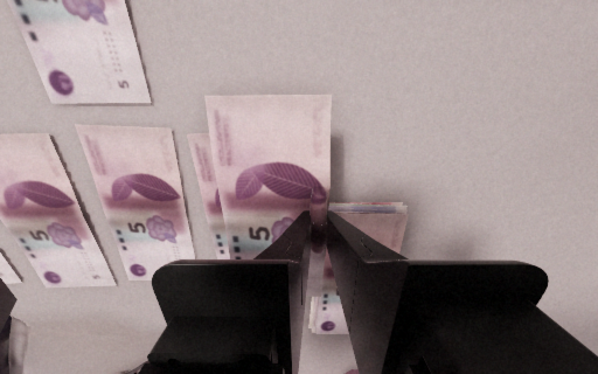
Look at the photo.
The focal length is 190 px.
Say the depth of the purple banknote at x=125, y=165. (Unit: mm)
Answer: 136 mm.
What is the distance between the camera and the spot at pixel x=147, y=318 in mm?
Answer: 191 mm.
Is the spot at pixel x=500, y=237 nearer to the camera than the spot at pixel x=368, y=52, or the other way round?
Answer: The spot at pixel x=368, y=52.
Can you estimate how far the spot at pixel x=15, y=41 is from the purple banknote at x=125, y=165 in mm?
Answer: 86 mm.
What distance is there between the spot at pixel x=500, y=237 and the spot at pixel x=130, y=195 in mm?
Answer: 318 mm.
